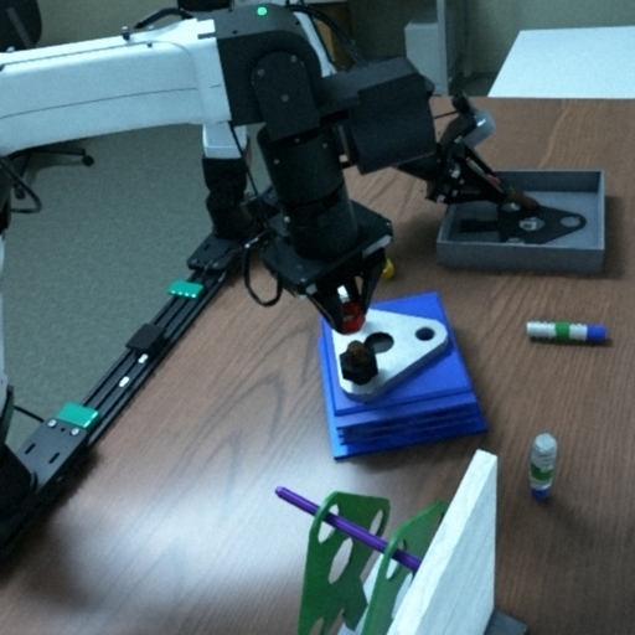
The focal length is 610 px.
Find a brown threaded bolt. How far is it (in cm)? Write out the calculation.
Position in the image: (352, 347)
Edge pixels: (354, 340), (358, 367)
Span in the image = sqrt((358 - 354)^2 + (367 - 340)^2) = 27 px
Real span: about 2.8 cm
Distance from the camera = focal length * real span / span in the image = 610 * 2.8 / 27 = 63.3 cm
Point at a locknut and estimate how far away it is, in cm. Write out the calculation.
Position in the image: (360, 319)
Edge pixels: (352, 334), (354, 304)
Span in the image = sqrt((354 - 352)^2 + (334 - 304)^2) = 30 px
Real span: about 3.0 cm
Distance from the camera = focal length * real span / span in the image = 610 * 3.0 / 30 = 61.0 cm
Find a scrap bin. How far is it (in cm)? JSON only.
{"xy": [584, 261], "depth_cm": 78.4}
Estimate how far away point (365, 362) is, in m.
0.622
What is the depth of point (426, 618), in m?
0.314
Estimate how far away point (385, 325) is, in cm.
69.4
